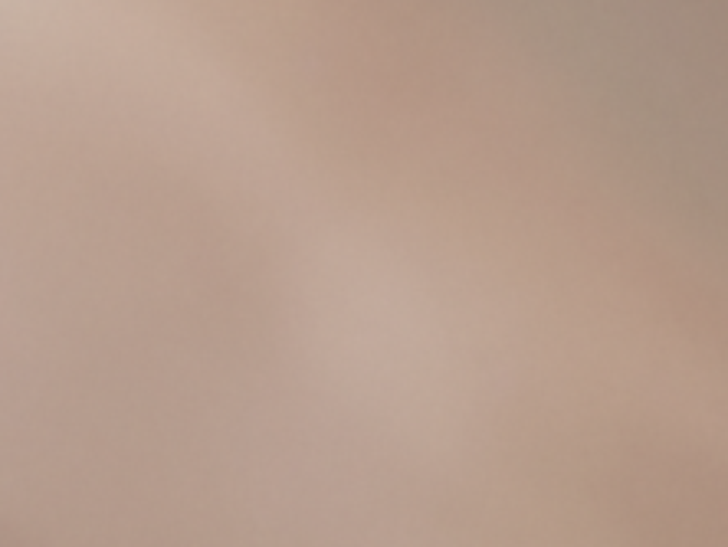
Prompt: Compute the depth of the surface at (231,427) in camera coordinates. Measure in inches. No need to be exact. Say it as you would aloud.
Response: four inches

Prompt: What distance is the surface at (198,40) from the camera at in inches? No need to be exact. Say it as you would aloud.
Response: five inches

Prompt: Depth reading at the surface at (411,492) in inches? No need to be exact. Say it as you would aloud.
Response: four inches

